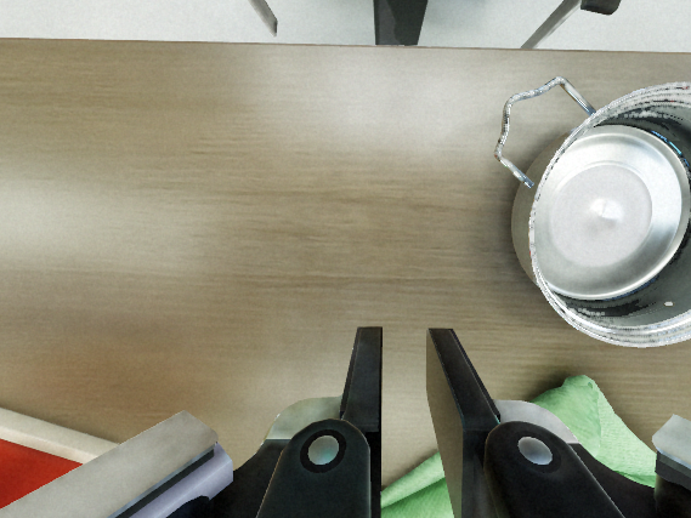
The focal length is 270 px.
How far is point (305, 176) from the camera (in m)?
0.129
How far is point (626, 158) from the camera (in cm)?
12.7
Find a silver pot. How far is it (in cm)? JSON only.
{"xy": [641, 185], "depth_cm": 12.9}
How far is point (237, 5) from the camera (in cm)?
75.1
